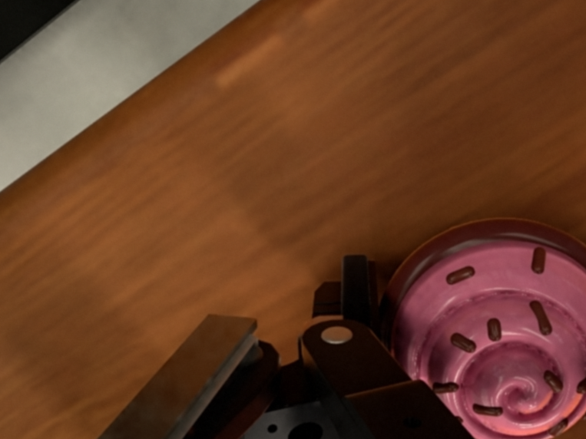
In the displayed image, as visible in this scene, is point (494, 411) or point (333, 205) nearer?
point (494, 411)

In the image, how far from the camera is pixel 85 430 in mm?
202

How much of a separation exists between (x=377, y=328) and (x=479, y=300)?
0.020 m

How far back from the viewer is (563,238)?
0.143 meters

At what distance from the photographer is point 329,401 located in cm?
11.4

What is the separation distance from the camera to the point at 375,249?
0.178 meters

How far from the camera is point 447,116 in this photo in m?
0.165

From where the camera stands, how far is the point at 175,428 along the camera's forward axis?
103mm

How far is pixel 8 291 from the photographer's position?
0.620 ft

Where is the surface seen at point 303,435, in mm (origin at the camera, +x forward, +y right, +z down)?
(123, 2, 36)

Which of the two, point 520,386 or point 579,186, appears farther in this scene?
point 579,186

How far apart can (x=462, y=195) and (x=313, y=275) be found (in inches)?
1.63

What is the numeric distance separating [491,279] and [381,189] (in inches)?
1.71

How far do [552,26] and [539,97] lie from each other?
0.052ft

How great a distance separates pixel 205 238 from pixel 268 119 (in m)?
0.034

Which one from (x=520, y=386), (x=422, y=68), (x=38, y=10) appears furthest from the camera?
(x=38, y=10)

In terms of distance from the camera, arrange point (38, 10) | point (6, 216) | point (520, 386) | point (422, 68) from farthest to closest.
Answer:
point (38, 10) > point (6, 216) > point (422, 68) > point (520, 386)

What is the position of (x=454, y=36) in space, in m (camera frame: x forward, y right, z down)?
(0.159, 0.036, -0.040)

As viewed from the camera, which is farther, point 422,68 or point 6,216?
point 6,216

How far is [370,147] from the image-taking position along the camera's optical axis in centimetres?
16.9

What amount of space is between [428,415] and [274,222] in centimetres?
8.5

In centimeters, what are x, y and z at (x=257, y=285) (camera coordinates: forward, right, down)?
(18.3, -0.9, 1.7)

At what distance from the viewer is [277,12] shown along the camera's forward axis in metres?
0.163
